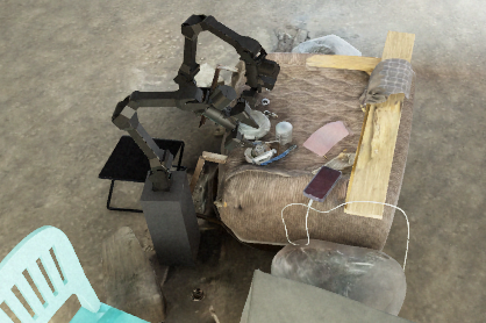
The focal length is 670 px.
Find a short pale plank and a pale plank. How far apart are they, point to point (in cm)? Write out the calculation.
Short pale plank: pixel (350, 64), depth ~ 277.3 cm
Pale plank: pixel (366, 181), depth ~ 228.4 cm
Difference across the image ~ 42.2 cm
Depth difference = 277.3 - 228.4 = 48.9 cm
Distance = sqrt(difference across the image**2 + depth difference**2) = sqrt(42.2**2 + 48.9**2) = 64.6 cm
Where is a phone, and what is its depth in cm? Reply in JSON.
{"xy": [315, 187], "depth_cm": 229.5}
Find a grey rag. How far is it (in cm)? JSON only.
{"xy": [383, 77], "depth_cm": 264.5}
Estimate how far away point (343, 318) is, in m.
1.817
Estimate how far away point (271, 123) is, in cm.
262.1
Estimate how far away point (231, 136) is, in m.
2.088
